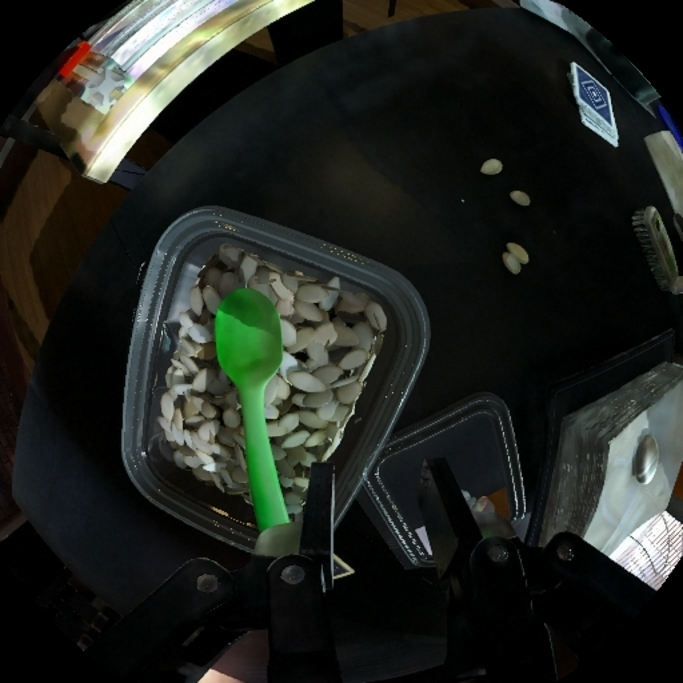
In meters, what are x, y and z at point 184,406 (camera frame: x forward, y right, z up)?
(0.146, -0.094, -0.039)

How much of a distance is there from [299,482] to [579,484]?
20.2 centimetres

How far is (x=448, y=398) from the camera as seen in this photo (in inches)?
7.41

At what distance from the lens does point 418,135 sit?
0.525 ft

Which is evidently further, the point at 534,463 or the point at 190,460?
the point at 534,463

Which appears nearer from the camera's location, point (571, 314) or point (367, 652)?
point (571, 314)

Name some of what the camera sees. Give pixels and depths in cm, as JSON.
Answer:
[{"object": "green spoon", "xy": [250, 339], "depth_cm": 13.4}]

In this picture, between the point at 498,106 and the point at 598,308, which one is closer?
the point at 498,106

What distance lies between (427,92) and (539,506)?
13.77 inches

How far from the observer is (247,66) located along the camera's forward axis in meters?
0.584

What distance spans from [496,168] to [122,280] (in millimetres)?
314

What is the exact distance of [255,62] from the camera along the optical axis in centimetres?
58.1

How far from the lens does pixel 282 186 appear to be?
16.9 cm

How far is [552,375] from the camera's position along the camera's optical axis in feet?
0.604

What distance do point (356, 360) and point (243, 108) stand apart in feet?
0.708

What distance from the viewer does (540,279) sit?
173 millimetres

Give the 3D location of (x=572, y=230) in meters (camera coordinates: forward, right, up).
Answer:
(0.165, 0.198, 0.095)

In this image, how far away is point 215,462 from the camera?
152 mm
